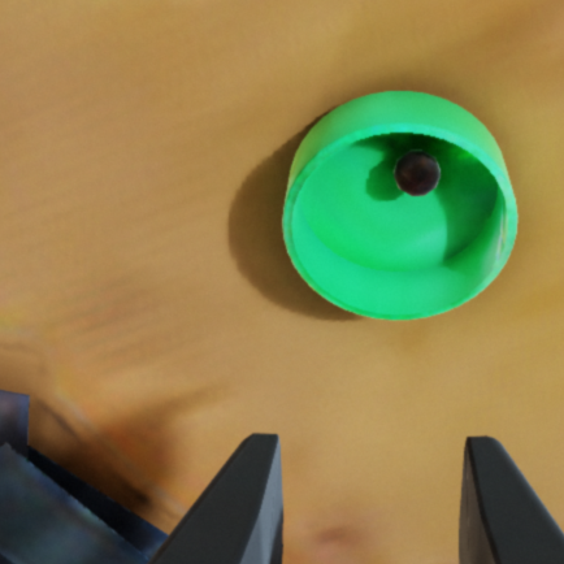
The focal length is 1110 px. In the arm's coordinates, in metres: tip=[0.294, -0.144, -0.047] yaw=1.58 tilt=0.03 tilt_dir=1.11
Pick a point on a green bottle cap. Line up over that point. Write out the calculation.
Green bottle cap: at (423, 263)
Spot straight below the gripper: (369, 218)
Gap right in the picture ≈ 0.008 m
Gap up in the picture ≈ -0.007 m
Picture right, in the arm's axes = (cos(yaw), sin(yaw)) = (cos(1.58), sin(1.58)) = (-0.009, 1.000)
Picture up, in the arm's axes = (-sin(yaw), cos(yaw)) = (-1.000, -0.009)
Move = gap right × picture right + gap up × picture up = 0.008 × (-0.009, 1.000) + (-0.007) × (-1.000, -0.009) = (0.007, 0.008) m
Goal = tip + move = (0.294, -0.144) + (0.007, 0.008) = (0.301, -0.136) m
Distance to move = √(0.007² + 0.008²) = 0.011 m
Lined up before the move (within 0.02 m)? 0.011 < 0.02, so yes
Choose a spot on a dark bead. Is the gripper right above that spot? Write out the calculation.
Dark bead: at (417, 181)
Spot straight below the gripper: (369, 218)
Gap right in the picture ≈ 0.006 m
Gap up in the picture ≈ 0.011 m
Picture right, in the arm's axes = (cos(yaw), sin(yaw)) = (cos(1.58), sin(1.58)) = (-0.009, 1.000)
Picture up, in the arm's axes = (-sin(yaw), cos(yaw)) = (-1.000, -0.009)
Move = gap right × picture right + gap up × picture up = 0.006 × (-0.009, 1.000) + 0.011 × (-1.000, -0.009) = (-0.011, 0.006) m
Goal = tip + move = (0.294, -0.144) + (-0.011, 0.006) = (0.283, -0.138) m
Distance to move = √((-0.011)² + 0.006²) = 0.013 m
Lined up (within 0.02 m)? 0.013 < 0.02, so yes
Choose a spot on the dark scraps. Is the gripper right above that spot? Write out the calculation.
Dark scraps: at (5, 517)
Spot straight below the gripper: (369, 218)
Gap right in the picture ≈ -0.055 m
Gap up in the picture ≈ -0.052 m
Picture right, in the arm's axes = (cos(yaw), sin(yaw)) = (cos(1.58), sin(1.58)) = (-0.009, 1.000)
Picture up, in the arm's axes = (-sin(yaw), cos(yaw)) = (-1.000, -0.009)
Move = gap right × picture right + gap up × picture up = -0.055 × (-0.009, 1.000) + (-0.052) × (-1.000, -0.009) = (0.052, -0.055) m
Goal = tip + move = (0.294, -0.144) + (0.052, -0.055) = (0.346, -0.199) m
Distance to move = √(0.052² + (-0.055)²) = 0.076 m
Lined up (within 0.02 m)? 0.076 ≥ 0.02, so no
